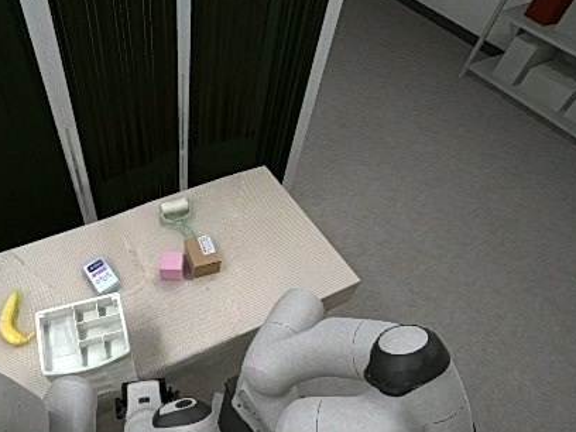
Query: Is pixel (17, 294) or is pixel (192, 222) the farther one from the camera?
Result: Pixel (192, 222), by depth.
Query: Is pixel (170, 336) or is pixel (62, 355) the farther one from the camera?
Result: Pixel (170, 336), by depth.
Query: Estimate depth: pixel (161, 373). Give it in m. Round it.
Result: About 1.2 metres.
